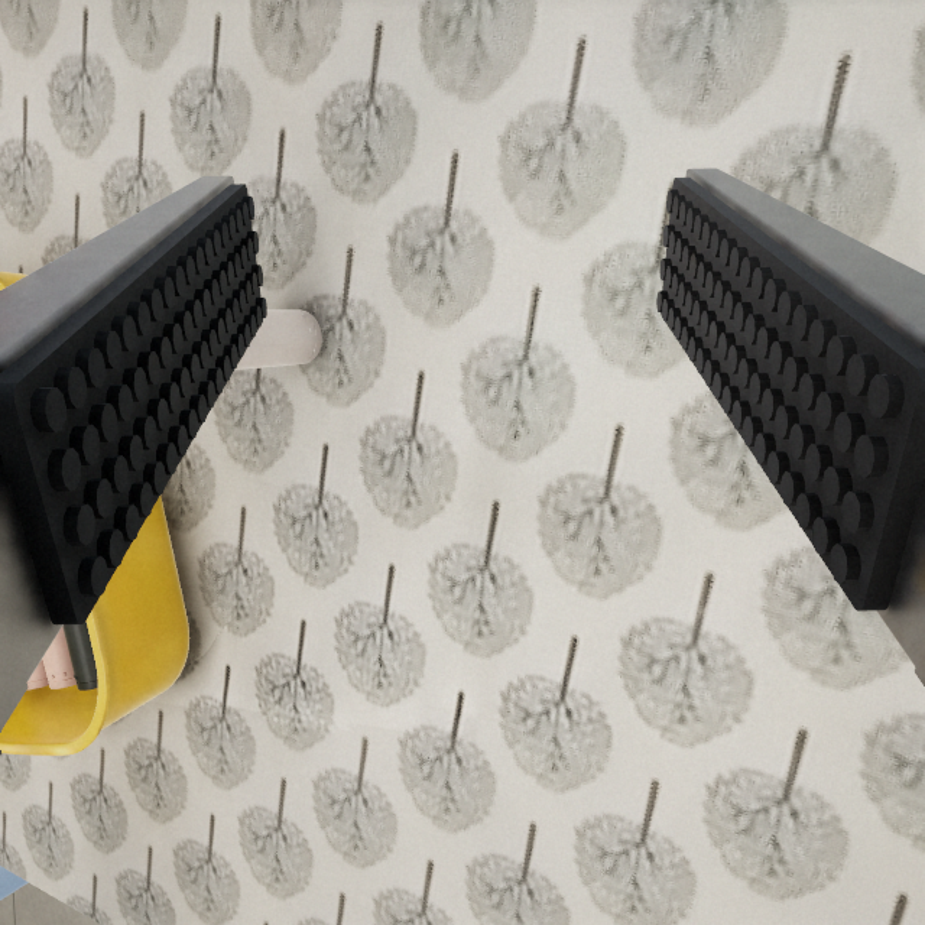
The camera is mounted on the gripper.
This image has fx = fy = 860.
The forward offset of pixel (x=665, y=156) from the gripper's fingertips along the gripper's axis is 0.188 meters.
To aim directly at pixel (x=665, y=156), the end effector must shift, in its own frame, down.
